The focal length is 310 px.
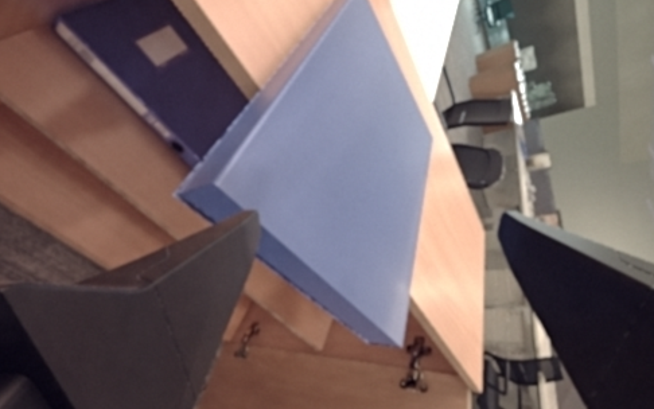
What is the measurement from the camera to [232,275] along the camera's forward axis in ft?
0.30

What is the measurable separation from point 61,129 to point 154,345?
57.7 cm

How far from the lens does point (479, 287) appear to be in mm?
700

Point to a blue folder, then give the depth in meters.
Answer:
(292, 144), 0.214 meters

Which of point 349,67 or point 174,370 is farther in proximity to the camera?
point 349,67

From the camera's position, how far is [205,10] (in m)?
0.22

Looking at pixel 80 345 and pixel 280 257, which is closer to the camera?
pixel 80 345

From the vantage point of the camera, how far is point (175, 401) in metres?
0.07

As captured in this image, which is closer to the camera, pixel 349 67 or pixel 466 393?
pixel 349 67

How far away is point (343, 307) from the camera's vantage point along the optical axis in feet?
0.82

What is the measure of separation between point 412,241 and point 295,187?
0.19m

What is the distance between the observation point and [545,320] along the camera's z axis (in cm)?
8.2

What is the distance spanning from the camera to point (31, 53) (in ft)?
1.59

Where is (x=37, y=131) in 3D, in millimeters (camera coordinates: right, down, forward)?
(-680, -176, 800)

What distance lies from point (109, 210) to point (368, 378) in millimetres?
801

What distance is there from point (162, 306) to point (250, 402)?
0.99 meters

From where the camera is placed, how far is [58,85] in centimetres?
50.3

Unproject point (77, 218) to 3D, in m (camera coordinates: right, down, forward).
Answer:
(-0.612, 0.035, 0.833)
